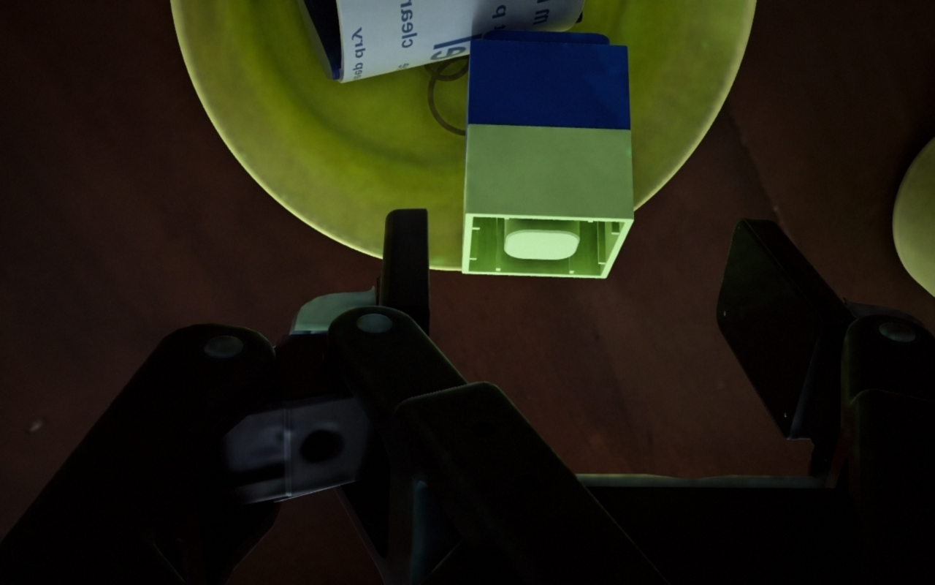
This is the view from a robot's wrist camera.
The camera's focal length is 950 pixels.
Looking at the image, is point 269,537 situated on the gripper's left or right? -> Left
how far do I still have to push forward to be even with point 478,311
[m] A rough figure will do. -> 0.08 m
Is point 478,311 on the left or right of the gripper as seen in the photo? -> Left
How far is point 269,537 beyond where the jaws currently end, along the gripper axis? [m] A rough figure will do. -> 0.06 m
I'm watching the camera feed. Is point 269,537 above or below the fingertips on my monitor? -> Below
